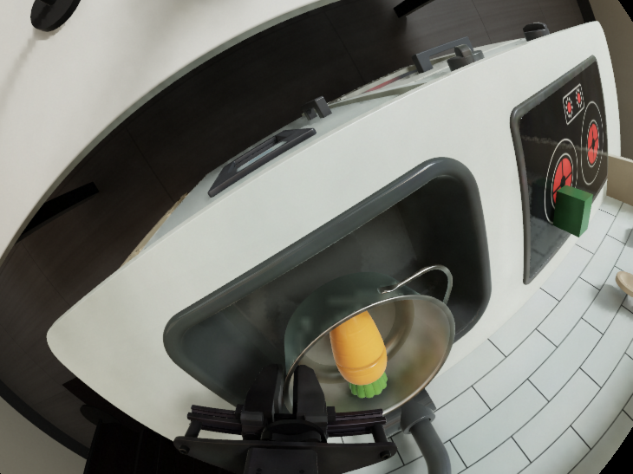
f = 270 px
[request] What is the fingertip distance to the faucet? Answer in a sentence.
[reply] The gap between the jaw tips and the faucet is about 14.0 cm.
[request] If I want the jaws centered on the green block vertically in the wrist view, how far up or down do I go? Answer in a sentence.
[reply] In the wrist view, the vertical jog that puts the tool tip in line with the green block is 10.3 cm up.
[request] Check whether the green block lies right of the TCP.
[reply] yes
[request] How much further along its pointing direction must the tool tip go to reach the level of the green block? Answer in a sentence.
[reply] The forward distance from the fingertips along the gripper's axis to the green block is 2.2 cm.
